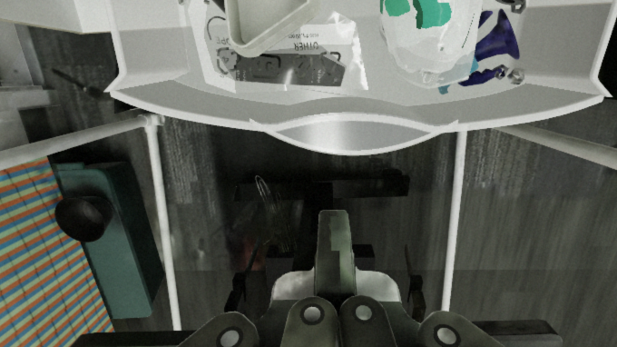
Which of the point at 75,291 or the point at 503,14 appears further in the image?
the point at 75,291

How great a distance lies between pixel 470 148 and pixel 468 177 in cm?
11.5

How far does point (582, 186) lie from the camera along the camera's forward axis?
3.635ft

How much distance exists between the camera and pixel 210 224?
49.29 inches

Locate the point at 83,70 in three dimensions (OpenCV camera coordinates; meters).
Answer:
(-0.774, -0.354, 1.089)

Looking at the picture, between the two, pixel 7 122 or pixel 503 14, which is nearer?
pixel 503 14

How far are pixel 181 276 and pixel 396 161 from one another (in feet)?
3.45

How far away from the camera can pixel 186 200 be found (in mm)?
1223

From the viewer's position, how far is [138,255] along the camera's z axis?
113.6cm

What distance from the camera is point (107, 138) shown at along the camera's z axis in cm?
116.1

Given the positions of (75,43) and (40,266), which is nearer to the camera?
(40,266)

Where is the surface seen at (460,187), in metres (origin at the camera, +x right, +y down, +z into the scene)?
(0.576, 0.054, 1.101)

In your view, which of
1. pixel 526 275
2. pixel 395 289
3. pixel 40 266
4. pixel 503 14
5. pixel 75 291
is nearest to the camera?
pixel 395 289

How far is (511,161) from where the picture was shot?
1094 millimetres

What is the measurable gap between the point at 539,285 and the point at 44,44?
212.6 cm

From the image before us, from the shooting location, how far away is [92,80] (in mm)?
1097

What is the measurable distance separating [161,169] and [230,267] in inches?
19.67

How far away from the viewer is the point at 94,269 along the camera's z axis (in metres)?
1.11

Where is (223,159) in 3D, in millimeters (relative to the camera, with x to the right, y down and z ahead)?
(-318, -52, 1160)

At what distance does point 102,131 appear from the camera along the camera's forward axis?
33.30 inches

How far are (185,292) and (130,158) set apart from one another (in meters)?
0.63

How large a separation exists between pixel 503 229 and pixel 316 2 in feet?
4.49

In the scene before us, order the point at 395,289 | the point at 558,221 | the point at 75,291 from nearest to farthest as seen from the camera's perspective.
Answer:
1. the point at 395,289
2. the point at 75,291
3. the point at 558,221
